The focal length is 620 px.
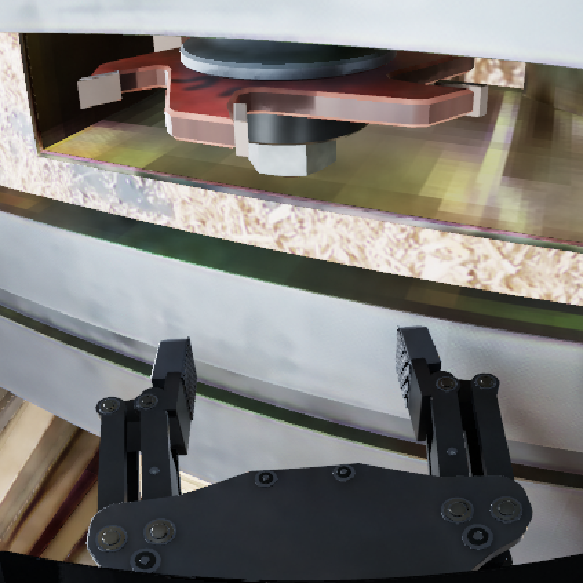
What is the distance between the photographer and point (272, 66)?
0.191 metres

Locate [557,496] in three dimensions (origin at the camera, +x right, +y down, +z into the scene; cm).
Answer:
(10.6, 8.9, 23.0)

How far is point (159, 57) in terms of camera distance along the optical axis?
0.232 metres

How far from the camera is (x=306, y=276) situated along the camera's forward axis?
0.230 m

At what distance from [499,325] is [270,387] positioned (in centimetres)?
11.1

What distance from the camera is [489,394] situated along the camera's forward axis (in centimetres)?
15.1

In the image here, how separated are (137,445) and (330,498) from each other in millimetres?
58

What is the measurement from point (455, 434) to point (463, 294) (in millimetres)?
84

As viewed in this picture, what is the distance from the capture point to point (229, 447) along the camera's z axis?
0.976 feet

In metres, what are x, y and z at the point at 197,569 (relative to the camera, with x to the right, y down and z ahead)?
(-0.018, 0.055, 0.112)

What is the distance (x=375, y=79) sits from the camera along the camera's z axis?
0.195m

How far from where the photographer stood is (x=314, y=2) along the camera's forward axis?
162 mm

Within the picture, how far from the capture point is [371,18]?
0.158 m

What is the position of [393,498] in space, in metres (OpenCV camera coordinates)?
(0.021, 0.044, 0.124)

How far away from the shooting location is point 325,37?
16.7cm

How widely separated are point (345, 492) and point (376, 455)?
13.6 cm
